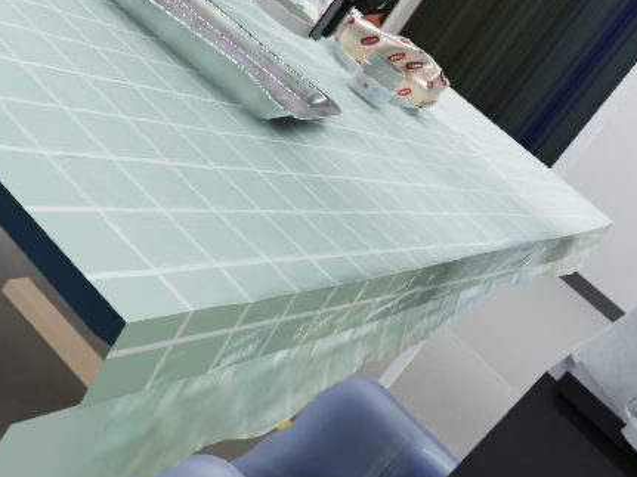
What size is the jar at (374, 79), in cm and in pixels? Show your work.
True size ~ 4.8 cm
Opposite edges: (357, 66), (393, 94)
Size in the image = sqrt((393 - 357)**2 + (94 - 66)**2) = 46 px
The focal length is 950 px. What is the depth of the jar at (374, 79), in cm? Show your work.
Depth = focal length * true size / size in the image = 950 * 4.8 / 46 = 99.1 cm
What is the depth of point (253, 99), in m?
0.675
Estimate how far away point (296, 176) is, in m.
0.623
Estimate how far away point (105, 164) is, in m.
0.442
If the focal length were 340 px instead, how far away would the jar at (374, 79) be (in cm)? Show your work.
Depth = focal length * true size / size in the image = 340 * 4.8 / 46 = 35.5 cm
